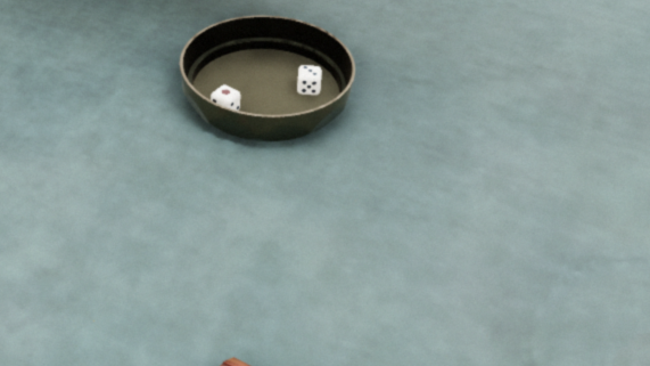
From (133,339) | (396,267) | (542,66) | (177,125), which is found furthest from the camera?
(542,66)

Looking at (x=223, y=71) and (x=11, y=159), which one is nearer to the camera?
(x=11, y=159)

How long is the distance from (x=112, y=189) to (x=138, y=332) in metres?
0.09

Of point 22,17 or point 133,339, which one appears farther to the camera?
point 22,17

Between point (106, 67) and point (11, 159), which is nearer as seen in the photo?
point (11, 159)

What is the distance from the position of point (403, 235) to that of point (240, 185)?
0.08 metres

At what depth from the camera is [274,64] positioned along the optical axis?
2.239 ft

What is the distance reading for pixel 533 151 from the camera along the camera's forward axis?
650 millimetres

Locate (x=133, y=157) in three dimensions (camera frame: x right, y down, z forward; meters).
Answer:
(-0.086, -0.011, 0.626)

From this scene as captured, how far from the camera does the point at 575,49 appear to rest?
2.354ft

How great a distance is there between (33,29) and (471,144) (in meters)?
0.23

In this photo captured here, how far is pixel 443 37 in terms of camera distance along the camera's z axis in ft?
2.36

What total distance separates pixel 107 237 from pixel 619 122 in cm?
25.4

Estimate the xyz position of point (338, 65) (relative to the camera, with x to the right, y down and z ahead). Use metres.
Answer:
(0.007, -0.057, 0.677)

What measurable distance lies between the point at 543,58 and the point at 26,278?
293mm

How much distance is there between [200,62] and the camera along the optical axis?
673 mm

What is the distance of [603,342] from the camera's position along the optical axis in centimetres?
55.7

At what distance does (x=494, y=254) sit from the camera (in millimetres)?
592

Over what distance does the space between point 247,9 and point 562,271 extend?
23.4cm

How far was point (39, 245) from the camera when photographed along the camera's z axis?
0.58 metres

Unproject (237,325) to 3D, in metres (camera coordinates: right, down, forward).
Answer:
(-0.035, 0.056, 0.550)

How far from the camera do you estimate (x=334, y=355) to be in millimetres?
541

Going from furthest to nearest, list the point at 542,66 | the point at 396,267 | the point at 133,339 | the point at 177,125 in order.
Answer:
the point at 542,66
the point at 177,125
the point at 396,267
the point at 133,339
